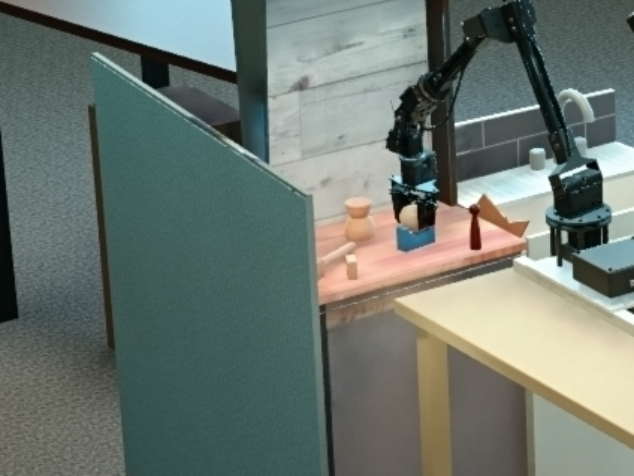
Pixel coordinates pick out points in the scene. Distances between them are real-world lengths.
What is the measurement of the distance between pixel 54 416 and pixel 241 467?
0.83 meters

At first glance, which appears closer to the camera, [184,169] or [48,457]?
[184,169]

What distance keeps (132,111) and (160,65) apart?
1335 millimetres

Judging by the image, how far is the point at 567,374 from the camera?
13.002 ft

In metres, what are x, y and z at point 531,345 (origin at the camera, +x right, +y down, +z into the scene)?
(0.285, 0.142, 4.062)

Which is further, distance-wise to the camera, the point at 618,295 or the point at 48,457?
the point at 48,457

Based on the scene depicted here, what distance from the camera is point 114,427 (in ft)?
17.25

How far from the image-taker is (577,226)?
13.766 ft

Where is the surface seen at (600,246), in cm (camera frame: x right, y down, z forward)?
(38.7, 1.1, 418.5)

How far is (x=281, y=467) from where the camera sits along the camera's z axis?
4414mm

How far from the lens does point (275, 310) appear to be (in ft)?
14.15

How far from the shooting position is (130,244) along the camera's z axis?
4.81m

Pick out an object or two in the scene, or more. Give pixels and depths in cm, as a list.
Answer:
- blue block (402,238): 448.2 cm
- beige container (362,229): 453.5 cm

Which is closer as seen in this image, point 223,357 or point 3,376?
point 223,357

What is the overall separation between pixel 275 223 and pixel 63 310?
5.217 feet

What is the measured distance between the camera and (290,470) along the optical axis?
4.38m

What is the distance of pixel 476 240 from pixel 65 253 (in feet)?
5.73

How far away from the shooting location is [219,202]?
443.0 cm
